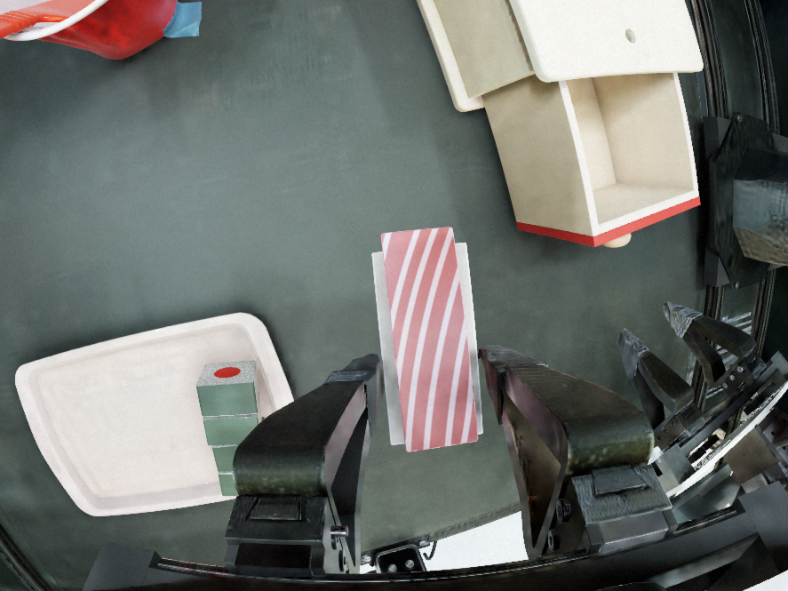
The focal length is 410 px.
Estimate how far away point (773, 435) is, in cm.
16.7
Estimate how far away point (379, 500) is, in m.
0.35
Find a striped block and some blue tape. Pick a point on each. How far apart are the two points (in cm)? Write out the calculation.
Striped block: at (416, 299), depth ≈ 13.6 cm
Blue tape: at (185, 27), depth ≈ 18.8 cm
Difference in the image plane ≈ 24.0 cm
Depth difference = 18.8 - 13.6 = 5.2 cm
Total distance = √(difference in the image plane² + depth difference²) = √(24.0² + 5.2²) = 24.6 cm
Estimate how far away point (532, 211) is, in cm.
25.8
